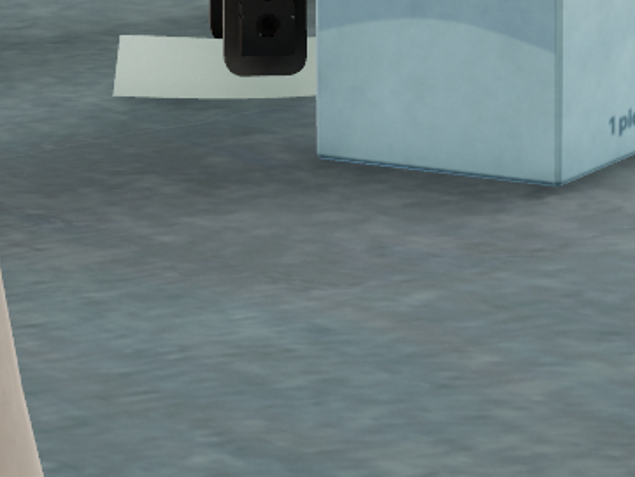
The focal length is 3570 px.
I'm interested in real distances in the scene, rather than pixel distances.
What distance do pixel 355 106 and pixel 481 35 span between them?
0.137 feet

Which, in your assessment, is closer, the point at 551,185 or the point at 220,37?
the point at 551,185

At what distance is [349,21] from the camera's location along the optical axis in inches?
35.34

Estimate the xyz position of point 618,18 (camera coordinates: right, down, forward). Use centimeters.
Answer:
(7.5, -5.5, 89.4)

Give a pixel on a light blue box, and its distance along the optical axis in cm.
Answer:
(490,49), 87.9 cm

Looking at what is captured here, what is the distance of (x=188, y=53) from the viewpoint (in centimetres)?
98.7

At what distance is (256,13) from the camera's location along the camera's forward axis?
3.093ft

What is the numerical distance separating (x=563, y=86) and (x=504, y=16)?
0.02 m

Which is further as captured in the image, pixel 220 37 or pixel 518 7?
pixel 220 37

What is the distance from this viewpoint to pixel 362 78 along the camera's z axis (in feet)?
2.95

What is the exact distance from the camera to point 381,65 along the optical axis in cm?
89.6

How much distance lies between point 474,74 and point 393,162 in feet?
0.11

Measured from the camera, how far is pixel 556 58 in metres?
0.87

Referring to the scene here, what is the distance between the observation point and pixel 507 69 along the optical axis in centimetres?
87.7

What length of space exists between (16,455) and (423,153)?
379 mm

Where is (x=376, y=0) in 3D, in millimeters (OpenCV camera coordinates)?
(15, -59, 892)

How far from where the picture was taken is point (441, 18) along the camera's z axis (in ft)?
2.90
